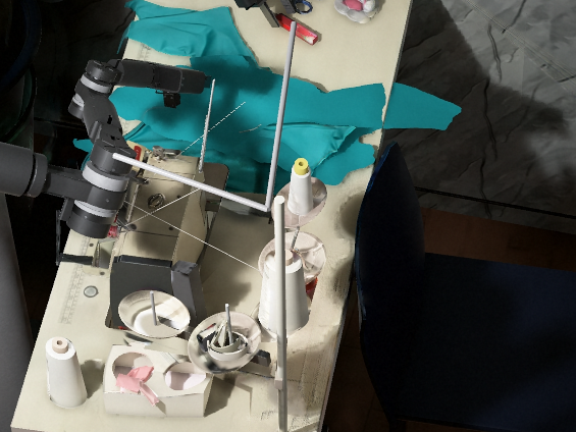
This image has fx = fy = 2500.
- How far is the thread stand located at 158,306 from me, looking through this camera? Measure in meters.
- approximately 4.37 m
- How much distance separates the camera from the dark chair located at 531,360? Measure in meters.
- approximately 4.97 m
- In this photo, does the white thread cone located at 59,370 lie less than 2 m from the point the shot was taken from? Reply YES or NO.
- NO
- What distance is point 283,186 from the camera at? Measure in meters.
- approximately 4.58 m
